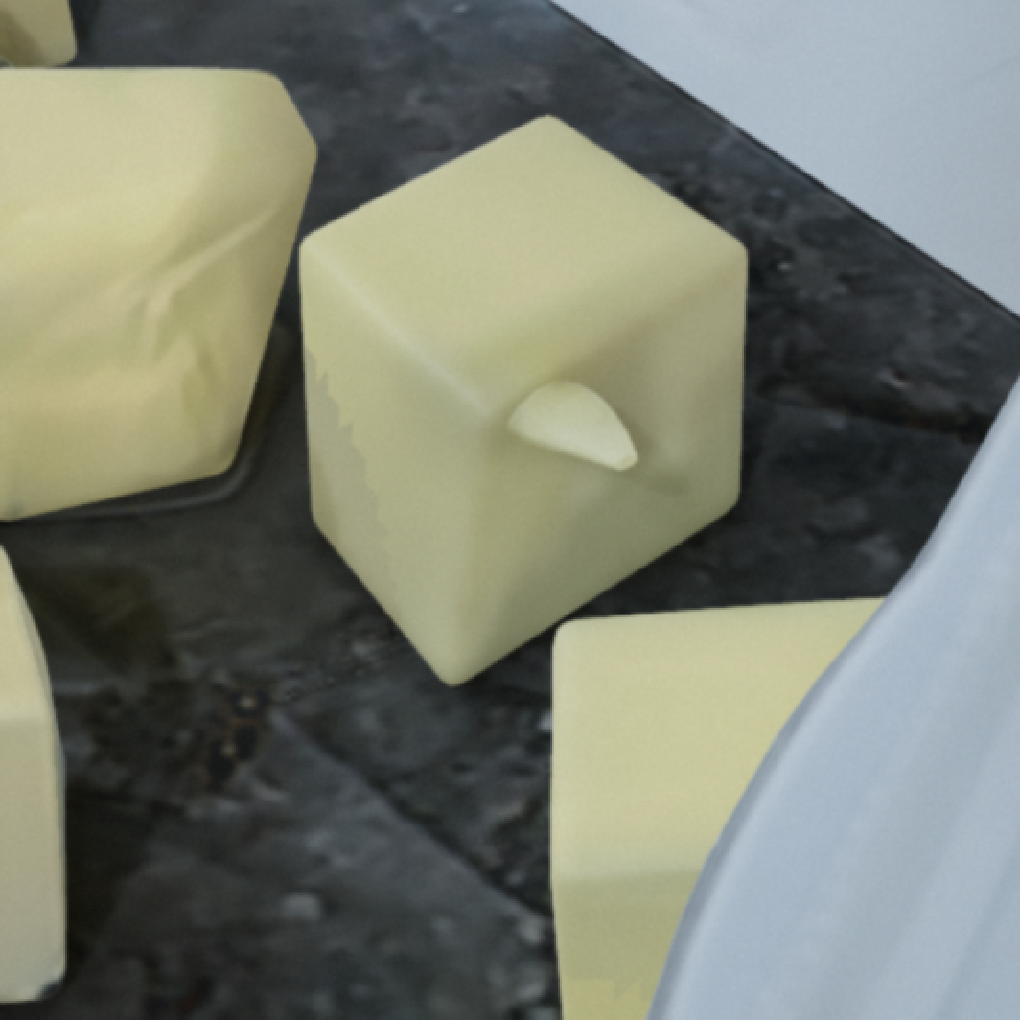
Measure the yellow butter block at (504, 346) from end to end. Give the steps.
Physical span ≈ 10.4 cm
Opposite edges: (401, 186), (646, 565)
Span in pixels = √((646 - 401)² + (565 - 186)²) = 451 px
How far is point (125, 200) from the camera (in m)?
0.75
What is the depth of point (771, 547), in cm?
77.1
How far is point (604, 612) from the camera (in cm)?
75.6
